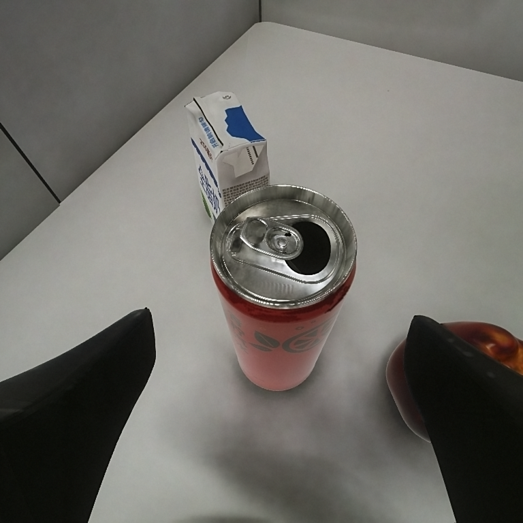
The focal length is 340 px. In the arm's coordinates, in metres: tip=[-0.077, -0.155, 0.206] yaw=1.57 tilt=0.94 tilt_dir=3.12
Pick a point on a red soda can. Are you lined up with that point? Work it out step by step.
Red soda can: at (301, 268)
Spot straight below the gripper: (273, 394)
Gap right in the image: about 0.013 m
Gap up in the image: about 0.053 m
Image right, in the arm's axes = (cos(yaw), sin(yaw)) = (cos(1.57), sin(1.57)) = (0.001, 1.000)
Image up, in the arm's axes = (-sin(yaw), cos(yaw)) = (-1.000, 0.001)
Move = gap right * image right + gap up * image up = 0.013 * (0.001, 1.000) + 0.053 * (-1.000, 0.001) = (-0.053, 0.013) m
New position = tip + move = (-0.077, -0.155) + (-0.053, 0.013) = (-0.130, -0.142) m
Distance to move = sqrt((-0.053)^2 + 0.013^2) = 0.055 m
Lined up (within 0.02 m)? 0.055 >= 0.02, so no
